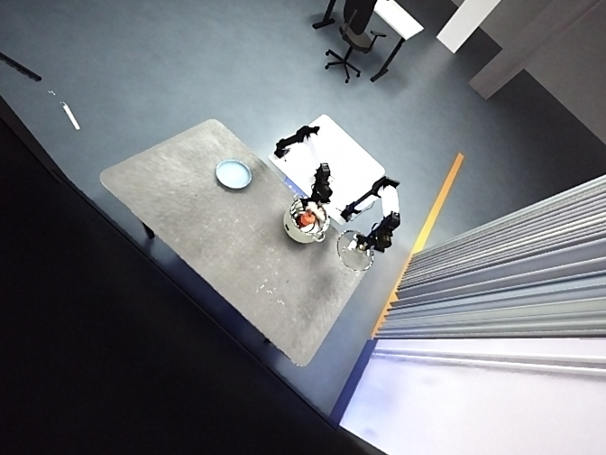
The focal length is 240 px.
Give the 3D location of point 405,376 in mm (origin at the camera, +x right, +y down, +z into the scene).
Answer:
(665, 971, 1508)

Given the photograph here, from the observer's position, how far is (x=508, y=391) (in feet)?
3.35

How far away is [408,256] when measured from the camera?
8.953 ft

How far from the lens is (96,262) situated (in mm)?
1596

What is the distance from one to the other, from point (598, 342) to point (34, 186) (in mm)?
3214

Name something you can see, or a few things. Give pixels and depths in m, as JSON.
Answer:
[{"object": "blue plate", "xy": [232, 174], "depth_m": 1.407}]

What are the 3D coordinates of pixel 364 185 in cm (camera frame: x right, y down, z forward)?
(46.2, -31.2, 178.7)

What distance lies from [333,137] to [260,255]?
1.14 m

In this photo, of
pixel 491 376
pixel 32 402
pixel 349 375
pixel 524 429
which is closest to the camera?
pixel 524 429

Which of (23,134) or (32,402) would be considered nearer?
(32,402)

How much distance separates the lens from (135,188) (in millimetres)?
1169

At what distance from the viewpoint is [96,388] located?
1.34 meters

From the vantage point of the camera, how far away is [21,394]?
47.99 inches

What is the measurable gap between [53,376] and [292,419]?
149.1 cm

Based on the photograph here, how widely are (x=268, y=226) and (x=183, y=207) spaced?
45.4 centimetres

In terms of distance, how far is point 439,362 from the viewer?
1393 millimetres

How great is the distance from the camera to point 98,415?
1.29 metres

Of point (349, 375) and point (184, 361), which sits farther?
point (349, 375)
